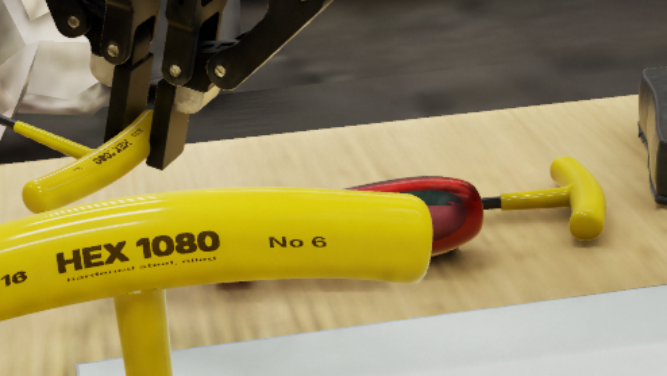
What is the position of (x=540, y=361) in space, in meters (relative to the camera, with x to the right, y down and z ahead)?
(0.071, 0.059, 0.615)

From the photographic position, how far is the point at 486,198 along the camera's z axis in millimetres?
768

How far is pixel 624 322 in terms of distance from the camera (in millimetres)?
643

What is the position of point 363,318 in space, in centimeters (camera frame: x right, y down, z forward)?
(1.1, 4.9, 67.3)

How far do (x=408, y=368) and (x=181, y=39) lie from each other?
151mm

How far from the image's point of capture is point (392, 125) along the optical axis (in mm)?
911

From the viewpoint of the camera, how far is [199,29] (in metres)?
0.665

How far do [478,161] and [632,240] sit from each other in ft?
0.420

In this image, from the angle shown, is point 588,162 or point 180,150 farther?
point 588,162

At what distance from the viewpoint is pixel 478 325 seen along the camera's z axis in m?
0.649

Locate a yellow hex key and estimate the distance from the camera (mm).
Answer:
(53,196), 650 mm

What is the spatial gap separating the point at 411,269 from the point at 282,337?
1.129ft

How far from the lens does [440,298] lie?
687 millimetres

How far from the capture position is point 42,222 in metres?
0.298

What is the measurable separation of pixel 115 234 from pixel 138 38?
39.5 centimetres

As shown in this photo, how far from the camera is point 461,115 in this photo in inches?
36.16

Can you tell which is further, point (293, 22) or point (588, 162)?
point (588, 162)
